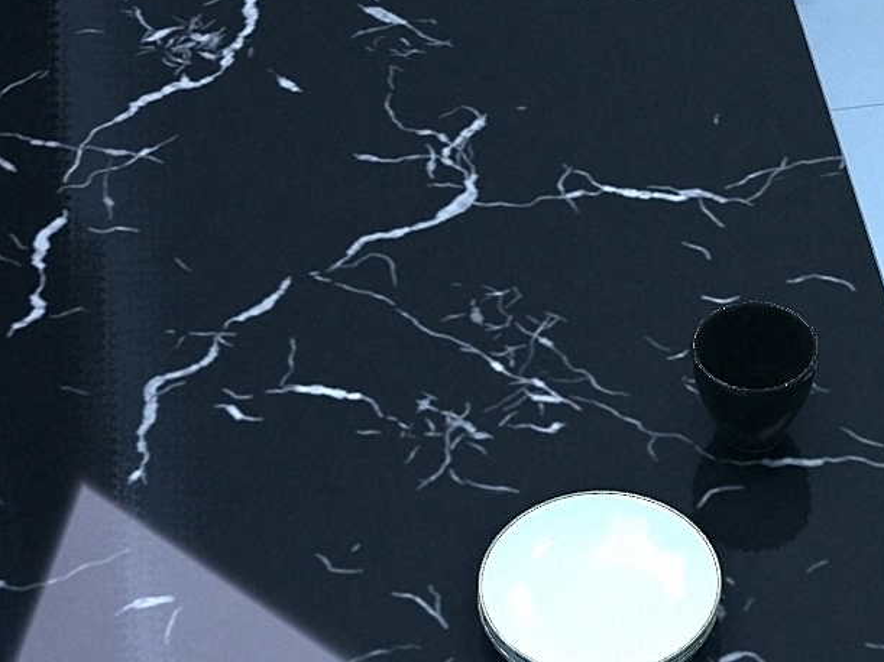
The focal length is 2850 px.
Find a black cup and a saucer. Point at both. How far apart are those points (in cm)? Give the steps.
Black cup: at (763, 370), depth ≈ 180.5 cm
Saucer: at (566, 581), depth ≈ 170.8 cm
Difference in the image plane ≈ 18.2 cm
Depth difference = 180.5 − 170.8 = 9.7 cm
Distance = √(difference in the image plane² + depth difference²) = √(18.2² + 9.7²) = 20.6 cm
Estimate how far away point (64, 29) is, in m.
2.046
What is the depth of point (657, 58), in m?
2.031
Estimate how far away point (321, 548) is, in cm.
174.5
